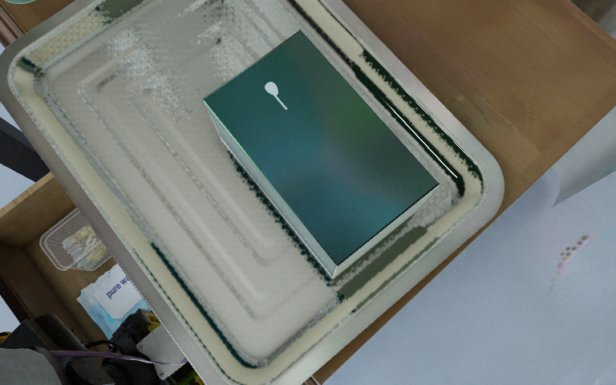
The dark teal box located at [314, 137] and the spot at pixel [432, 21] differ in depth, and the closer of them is the dark teal box located at [314, 137].
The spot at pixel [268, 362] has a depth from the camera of 0.375 m.
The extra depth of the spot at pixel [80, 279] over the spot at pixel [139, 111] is 0.356 m.
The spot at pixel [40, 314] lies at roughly 0.681 m from the camera.
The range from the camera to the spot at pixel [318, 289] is 0.391 m.
